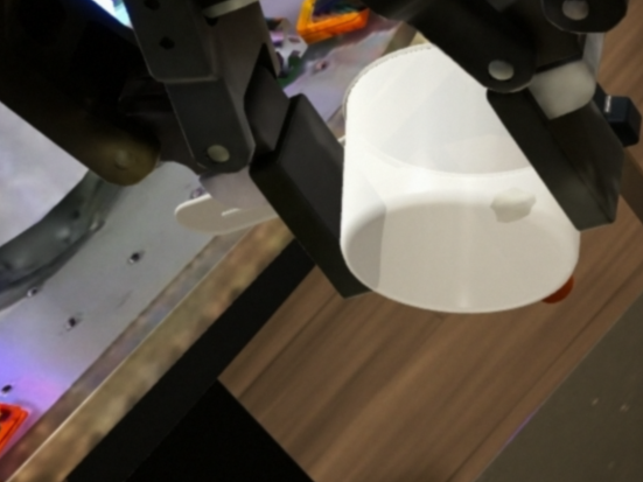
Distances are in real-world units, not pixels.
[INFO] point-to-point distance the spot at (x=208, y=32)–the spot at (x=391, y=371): 68.2 inches.
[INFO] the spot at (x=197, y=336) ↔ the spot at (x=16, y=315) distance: 3.5 inches.
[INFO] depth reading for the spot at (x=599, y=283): 79.9 inches.
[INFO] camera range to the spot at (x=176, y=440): 39.9 inches.
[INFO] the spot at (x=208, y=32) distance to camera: 15.1 inches.
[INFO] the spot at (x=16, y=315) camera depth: 38.7 inches.
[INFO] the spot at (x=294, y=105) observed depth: 16.5 inches.
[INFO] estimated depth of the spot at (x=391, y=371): 82.9 inches.
